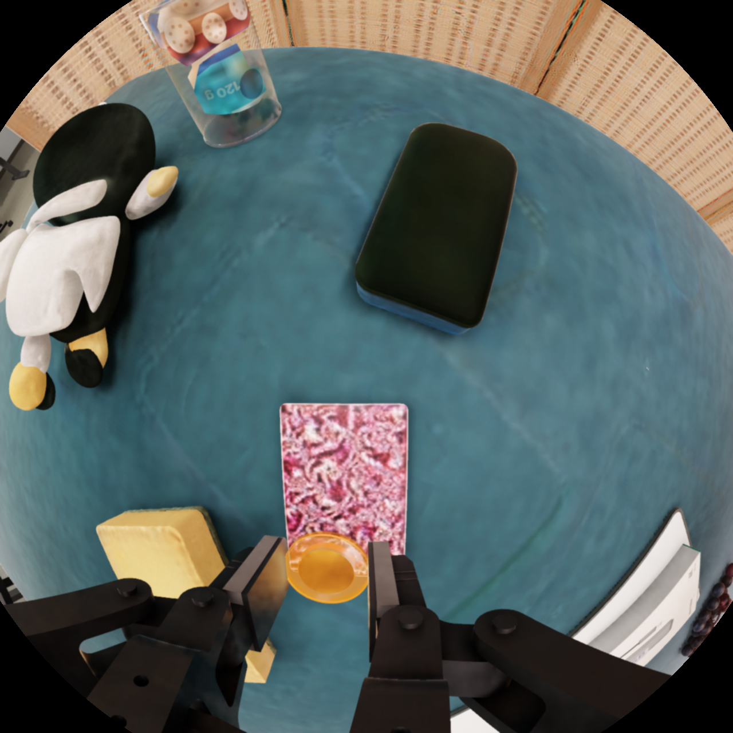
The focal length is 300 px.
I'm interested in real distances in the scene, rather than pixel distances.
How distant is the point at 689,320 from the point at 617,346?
4.46 inches

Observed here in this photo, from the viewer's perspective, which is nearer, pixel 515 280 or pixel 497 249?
pixel 497 249

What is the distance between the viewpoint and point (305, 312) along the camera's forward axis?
13.7cm

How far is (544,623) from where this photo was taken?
11.9 cm

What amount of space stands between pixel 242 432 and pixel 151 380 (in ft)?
0.206

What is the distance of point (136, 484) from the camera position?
0.421 ft

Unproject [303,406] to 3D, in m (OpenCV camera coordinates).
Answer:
(-0.027, 0.018, 0.128)

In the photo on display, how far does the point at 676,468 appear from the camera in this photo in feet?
0.418

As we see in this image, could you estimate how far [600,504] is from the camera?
0.416ft

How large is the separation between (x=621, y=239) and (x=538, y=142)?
0.301 ft

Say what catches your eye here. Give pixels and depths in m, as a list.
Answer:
- whiteboard eraser (430, 217): 0.116 m
- clear plastic jar (229, 73): 0.093 m
- white rectangular board (603, 607): 0.113 m

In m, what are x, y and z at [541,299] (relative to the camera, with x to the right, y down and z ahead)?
(0.093, -0.035, 0.138)

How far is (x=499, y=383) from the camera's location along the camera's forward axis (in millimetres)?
134

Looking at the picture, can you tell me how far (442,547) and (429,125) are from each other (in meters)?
0.221

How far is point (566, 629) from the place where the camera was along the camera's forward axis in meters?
0.118

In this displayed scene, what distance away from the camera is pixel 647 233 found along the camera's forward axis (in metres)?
0.144

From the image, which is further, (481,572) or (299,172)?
(299,172)
